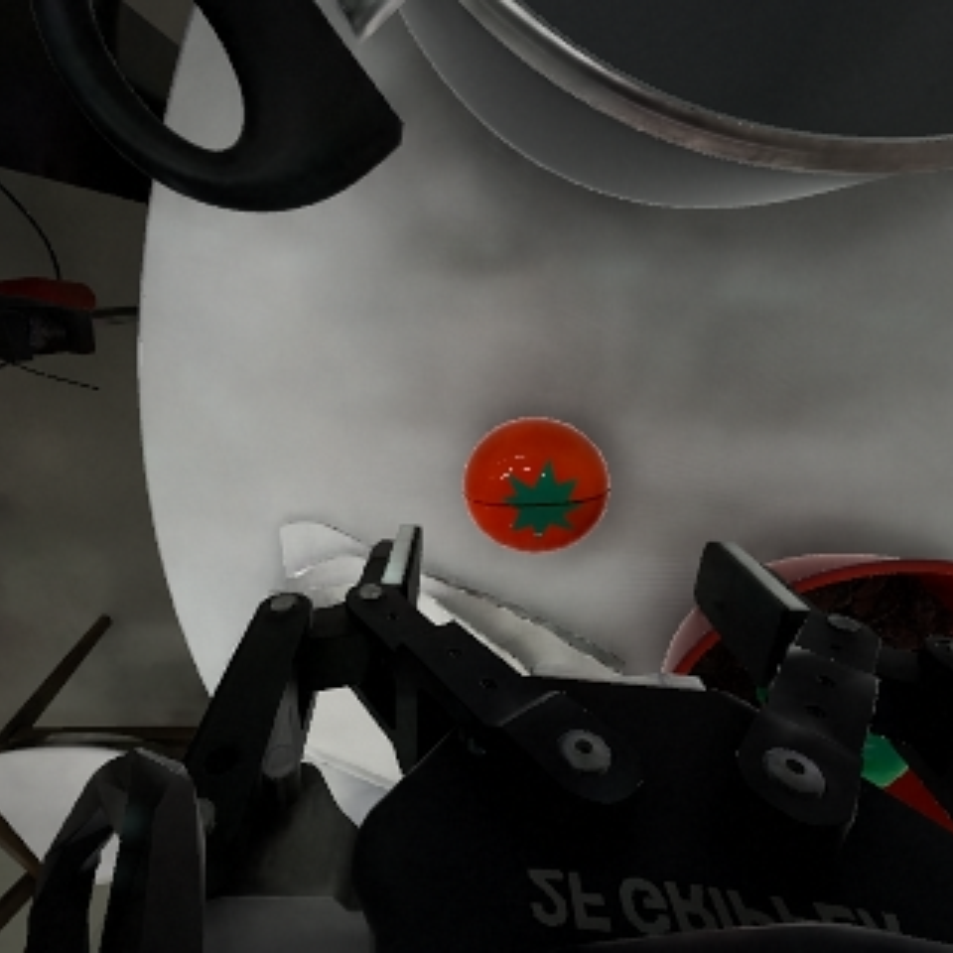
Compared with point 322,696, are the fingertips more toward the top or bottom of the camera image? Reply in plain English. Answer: The fingertips are closer to the top edge than point 322,696.
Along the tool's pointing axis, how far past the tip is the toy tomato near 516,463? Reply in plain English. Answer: To be level with the toy tomato near 516,463, the gripper must still advance 3.5cm.
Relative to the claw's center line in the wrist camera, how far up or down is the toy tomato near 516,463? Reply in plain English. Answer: The tool-frame vertical offset from the gripper line to the toy tomato near 516,463 comes out to 1.6cm up.
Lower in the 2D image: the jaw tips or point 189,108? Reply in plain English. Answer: In the 2D image, the jaw tips appear lower than point 189,108.
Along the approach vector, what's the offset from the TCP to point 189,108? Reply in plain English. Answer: To be level with point 189,108, the gripper must still advance 7.6cm.
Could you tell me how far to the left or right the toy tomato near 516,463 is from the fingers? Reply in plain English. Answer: Centering the tool tip on the toy tomato near 516,463 calls for a sideways translation of 0.9cm to the left.
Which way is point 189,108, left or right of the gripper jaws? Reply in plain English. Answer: To grasp point 189,108, the jaws have to slide left.
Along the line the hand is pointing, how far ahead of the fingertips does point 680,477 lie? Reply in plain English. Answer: The remaining forward travel before the fingers are even with point 680,477 is 7.7cm.
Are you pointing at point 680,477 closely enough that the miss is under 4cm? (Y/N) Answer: N
